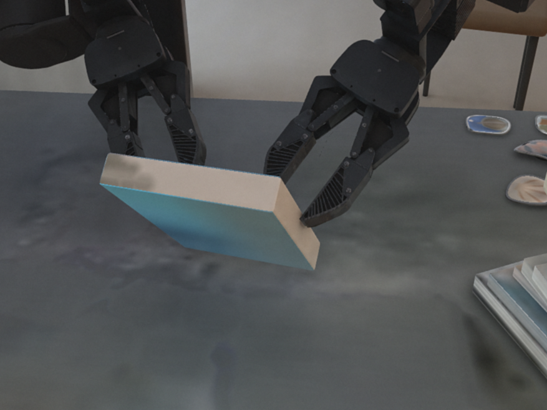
Distance of the point at (117, 96) from the lens?
Answer: 27.7 inches
Give me the direct distance from the point at (342, 106) to the point at (186, 197).
Answer: 7.0 inches
What is the depth value of the point at (342, 106)?
Answer: 25.4 inches
which is nearer, the point at (148, 74) or the point at (410, 23)
Answer: the point at (410, 23)
Work out how far the point at (148, 74) is from the point at (410, 23).
Answer: 10.8 inches
What depth does the camera see the point at (335, 172) at?
Answer: 24.9 inches
please estimate depth for the point at (186, 197)
Answer: 21.8 inches
Is the point at (517, 2) out past 20 inches from the camera? Return a boolean.
Answer: true
